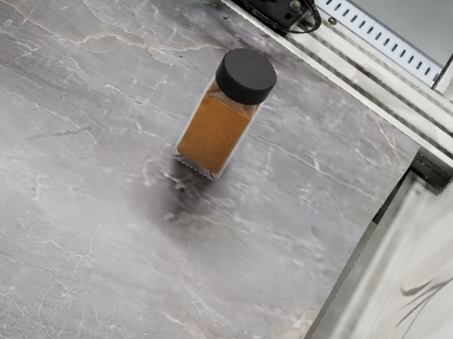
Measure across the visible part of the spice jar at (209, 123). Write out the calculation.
Real size ≈ 4.3 cm
Edge pixels: (192, 113), (240, 141)
Size in pixels = sqrt((240 - 192)^2 + (141 - 113)^2) = 56 px
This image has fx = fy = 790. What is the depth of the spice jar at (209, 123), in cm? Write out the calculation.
Depth = focal length * real size / size in pixels = 790 * 4.3 / 56 = 60.7 cm
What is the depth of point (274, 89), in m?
0.747
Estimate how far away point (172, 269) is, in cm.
57.6
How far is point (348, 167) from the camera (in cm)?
72.0
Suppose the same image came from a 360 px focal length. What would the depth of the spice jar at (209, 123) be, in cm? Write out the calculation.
Depth = focal length * real size / size in pixels = 360 * 4.3 / 56 = 27.6 cm
